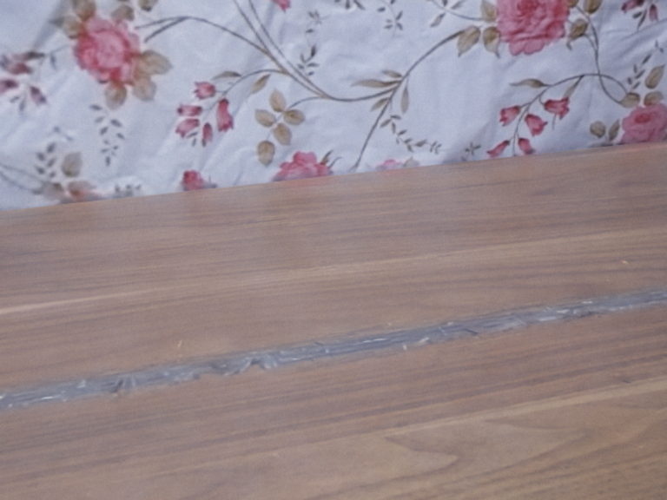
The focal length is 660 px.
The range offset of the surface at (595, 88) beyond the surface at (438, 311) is 23.5 centimetres.
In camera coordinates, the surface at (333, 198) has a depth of 61.2 centimetres.
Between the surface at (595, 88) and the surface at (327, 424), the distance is 50.1 centimetres.
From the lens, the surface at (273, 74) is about 61.6 centimetres away.
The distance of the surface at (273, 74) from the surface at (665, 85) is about 42.1 centimetres.
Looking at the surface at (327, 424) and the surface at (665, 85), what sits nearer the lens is the surface at (327, 424).
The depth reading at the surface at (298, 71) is 62.0 centimetres.
